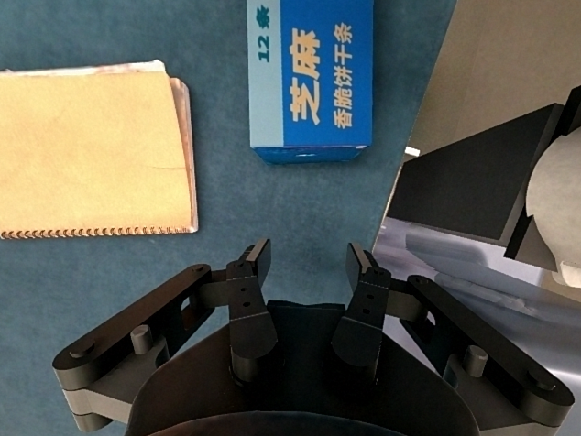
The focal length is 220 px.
The blue cookie box at pixel (330, 91) appears at a camera distance of 17cm.
Measured point to point, the tan notebook at pixel (15, 137) and the blue cookie box at pixel (330, 91) are 29cm apart.
The actual distance between pixel (65, 242) and pixel (136, 130) is close to 15cm.
